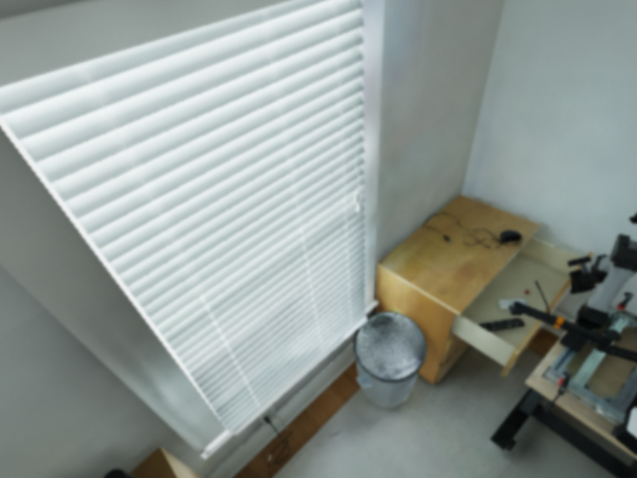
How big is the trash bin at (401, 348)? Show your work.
Real size ≈ 52.1 cm
Opposite edges: (367, 396), (404, 315)
Size in the image = √((404 − 367)² + (396 − 315)²) = 89 px
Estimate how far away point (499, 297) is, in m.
1.818
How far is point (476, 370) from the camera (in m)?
2.117
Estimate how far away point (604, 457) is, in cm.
161.0
